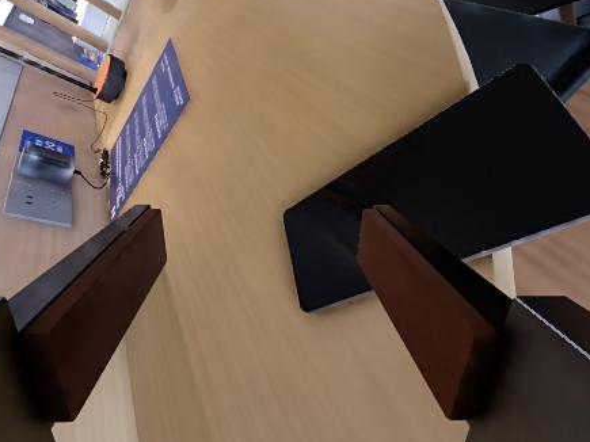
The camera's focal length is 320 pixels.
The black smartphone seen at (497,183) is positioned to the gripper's right.
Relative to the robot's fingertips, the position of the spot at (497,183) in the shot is higher.
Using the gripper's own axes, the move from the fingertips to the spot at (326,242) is 41 mm to the right, 54 mm down and 112 mm forward.
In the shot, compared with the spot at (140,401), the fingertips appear higher.
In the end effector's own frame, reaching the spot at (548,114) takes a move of 122 mm to the right, 26 mm up and 66 mm forward.
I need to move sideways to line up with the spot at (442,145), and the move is 94 mm to the right.
